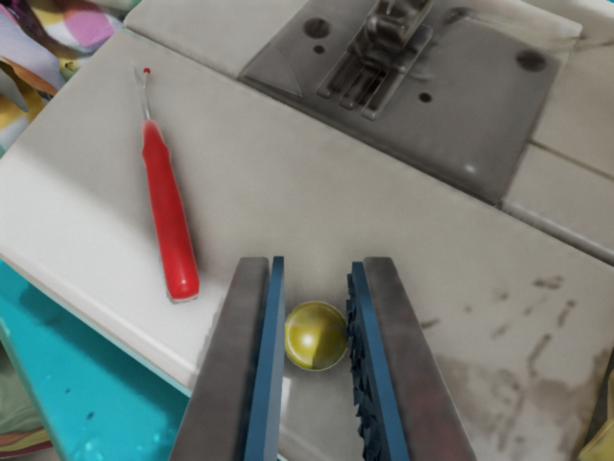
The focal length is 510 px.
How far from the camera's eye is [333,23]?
164 mm

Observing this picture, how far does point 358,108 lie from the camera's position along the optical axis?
0.149 meters

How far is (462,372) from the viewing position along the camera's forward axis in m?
0.116

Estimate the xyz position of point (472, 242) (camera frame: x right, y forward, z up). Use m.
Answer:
(0.042, 0.130, -0.003)

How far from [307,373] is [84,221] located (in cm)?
7.3

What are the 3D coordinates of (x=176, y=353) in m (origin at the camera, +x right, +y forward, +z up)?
(-0.031, 0.121, -0.030)

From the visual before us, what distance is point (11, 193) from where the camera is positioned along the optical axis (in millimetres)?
142

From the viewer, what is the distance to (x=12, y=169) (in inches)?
5.74

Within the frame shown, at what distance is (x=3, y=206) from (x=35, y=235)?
0.048ft

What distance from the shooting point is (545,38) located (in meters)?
0.161

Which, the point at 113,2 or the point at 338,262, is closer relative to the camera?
the point at 338,262

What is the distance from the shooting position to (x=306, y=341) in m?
0.106

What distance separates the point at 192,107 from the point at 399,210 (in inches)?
2.72

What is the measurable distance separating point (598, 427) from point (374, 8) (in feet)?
0.403

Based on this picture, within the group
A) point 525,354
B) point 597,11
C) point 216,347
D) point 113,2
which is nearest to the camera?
point 216,347

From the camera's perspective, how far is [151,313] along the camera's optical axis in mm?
126

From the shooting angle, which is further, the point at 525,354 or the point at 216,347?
the point at 525,354
